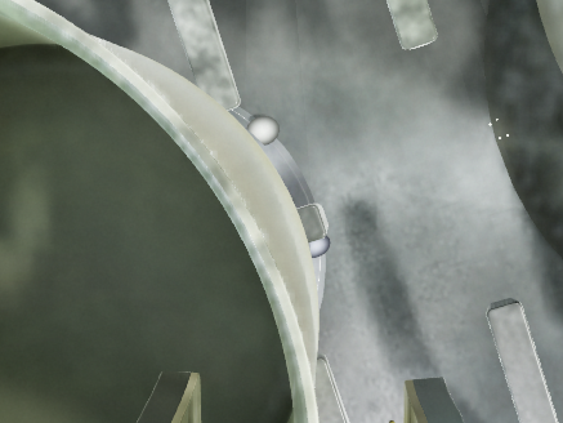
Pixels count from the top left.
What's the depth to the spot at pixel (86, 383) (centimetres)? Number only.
27.2

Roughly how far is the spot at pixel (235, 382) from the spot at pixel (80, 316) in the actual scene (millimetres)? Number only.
48

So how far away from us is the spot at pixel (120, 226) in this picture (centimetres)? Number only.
26.4

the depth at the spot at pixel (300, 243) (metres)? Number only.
0.224

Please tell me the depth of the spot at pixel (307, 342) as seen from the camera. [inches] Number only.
7.2

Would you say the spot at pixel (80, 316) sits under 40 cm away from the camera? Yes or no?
yes

